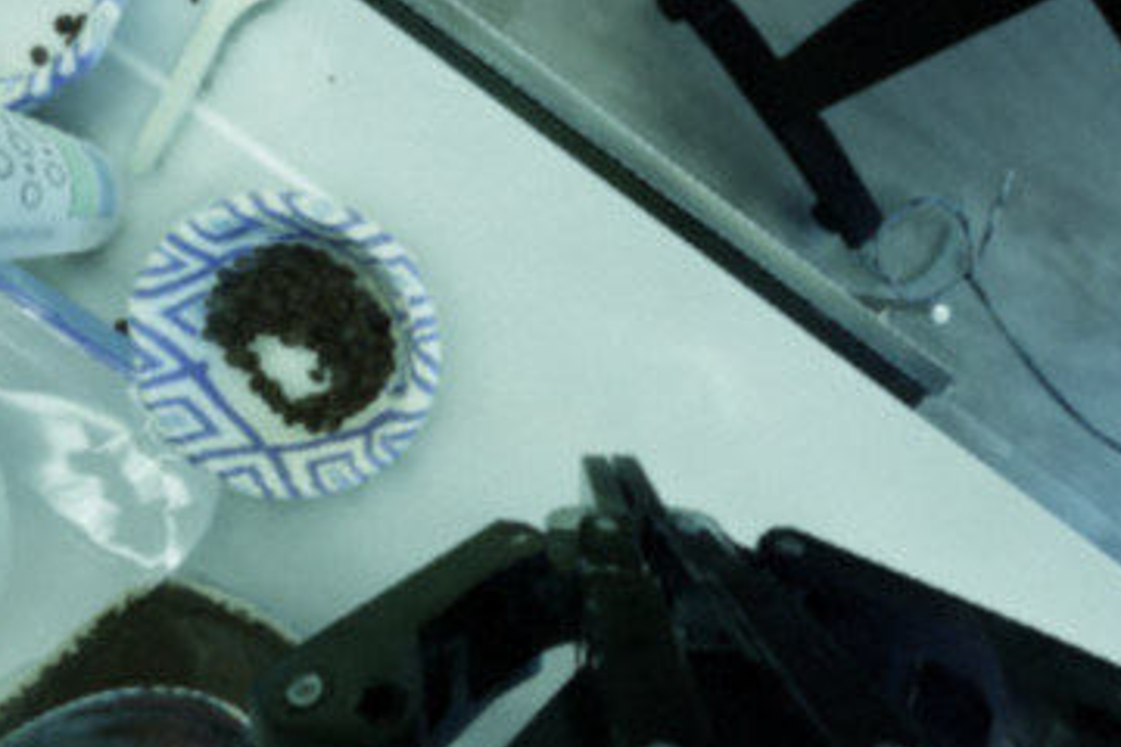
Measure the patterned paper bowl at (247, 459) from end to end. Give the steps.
Real span ≈ 14.9 cm
Endpoints: (247, 193), (322, 494)
Apparent span = √((322 − 247)² + (494 − 193)²) = 310 px
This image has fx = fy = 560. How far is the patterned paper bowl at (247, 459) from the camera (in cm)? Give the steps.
Depth = focal length × real span / apparent span = 560 × 14.9 / 310 = 26.9 cm
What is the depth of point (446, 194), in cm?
29.7
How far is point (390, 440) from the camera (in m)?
0.275
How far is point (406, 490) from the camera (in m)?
0.316
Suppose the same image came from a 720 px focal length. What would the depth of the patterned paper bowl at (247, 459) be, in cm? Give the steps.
Depth = focal length × real span / apparent span = 720 × 14.9 / 310 = 34.6 cm
